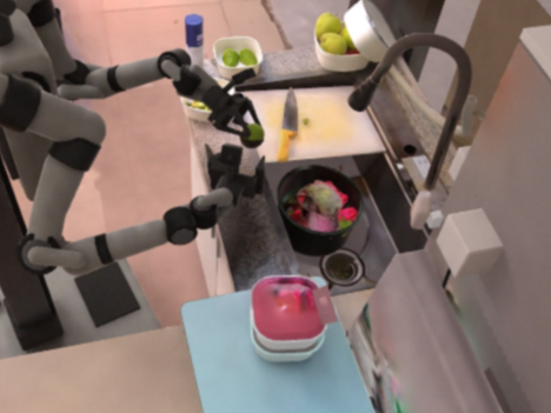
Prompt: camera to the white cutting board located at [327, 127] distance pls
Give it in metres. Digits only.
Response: 1.85

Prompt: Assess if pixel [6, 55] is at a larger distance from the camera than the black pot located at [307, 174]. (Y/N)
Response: N

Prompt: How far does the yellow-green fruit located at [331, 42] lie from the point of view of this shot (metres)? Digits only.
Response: 1.89

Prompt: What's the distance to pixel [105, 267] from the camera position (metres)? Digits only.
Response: 2.19

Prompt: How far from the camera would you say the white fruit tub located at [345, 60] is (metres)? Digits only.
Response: 1.92

